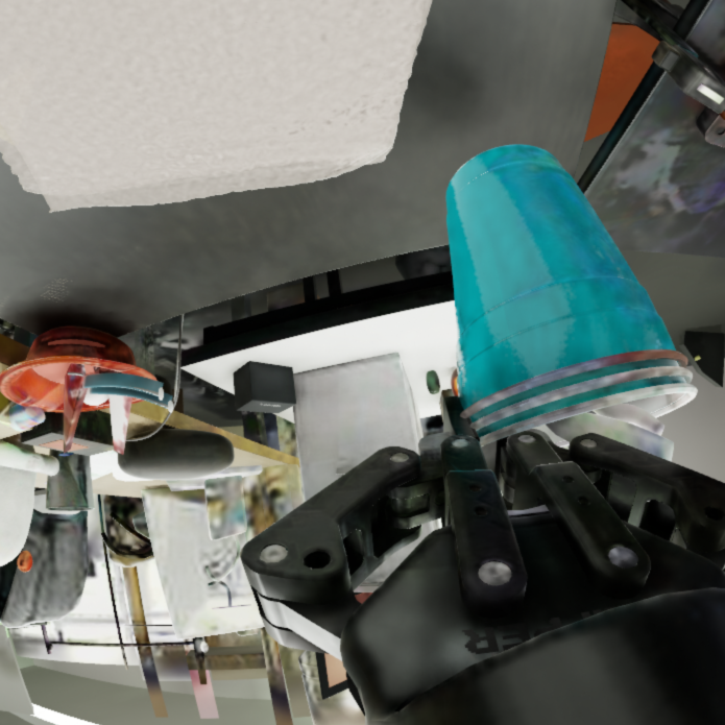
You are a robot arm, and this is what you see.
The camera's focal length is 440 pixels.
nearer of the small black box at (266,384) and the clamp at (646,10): the clamp
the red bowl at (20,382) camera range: 35cm
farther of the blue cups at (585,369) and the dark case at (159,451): the dark case
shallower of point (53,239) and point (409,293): point (53,239)
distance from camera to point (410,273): 139cm
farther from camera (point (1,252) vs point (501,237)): point (1,252)
